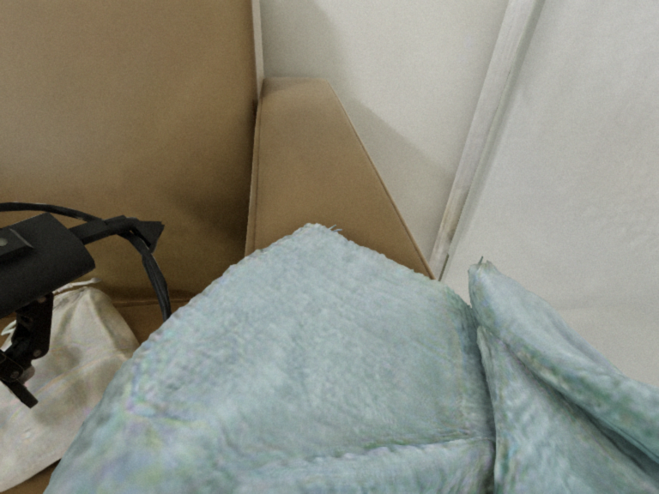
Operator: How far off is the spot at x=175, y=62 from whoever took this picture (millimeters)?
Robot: 370 millimeters.
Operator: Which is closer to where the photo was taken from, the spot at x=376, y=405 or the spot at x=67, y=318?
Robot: Should be the spot at x=376, y=405.
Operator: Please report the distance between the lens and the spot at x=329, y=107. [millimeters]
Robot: Looks like 381 millimeters.
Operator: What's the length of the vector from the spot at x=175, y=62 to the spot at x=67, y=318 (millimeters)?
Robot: 308 millimeters
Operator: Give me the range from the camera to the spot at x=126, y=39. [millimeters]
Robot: Estimated at 359 millimeters.
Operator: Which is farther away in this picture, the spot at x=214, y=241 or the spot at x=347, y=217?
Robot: The spot at x=214, y=241 is the farther one.
